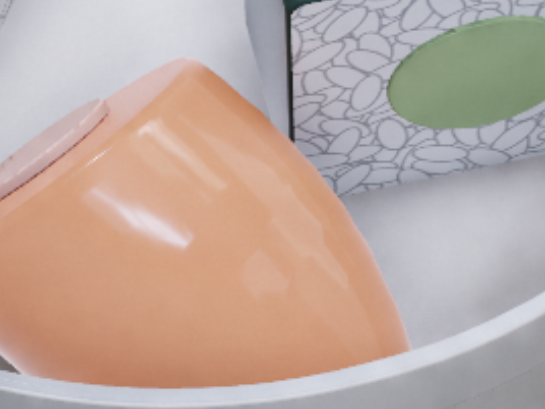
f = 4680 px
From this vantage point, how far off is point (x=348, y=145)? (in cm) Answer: approximately 44 cm
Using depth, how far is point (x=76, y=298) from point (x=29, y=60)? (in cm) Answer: approximately 5 cm
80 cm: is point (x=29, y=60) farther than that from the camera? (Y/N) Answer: N
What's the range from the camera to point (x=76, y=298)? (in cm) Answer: approximately 41 cm
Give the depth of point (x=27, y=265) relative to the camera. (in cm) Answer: approximately 41 cm
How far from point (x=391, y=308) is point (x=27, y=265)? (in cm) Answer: approximately 3 cm
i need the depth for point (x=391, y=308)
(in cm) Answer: approximately 43 cm
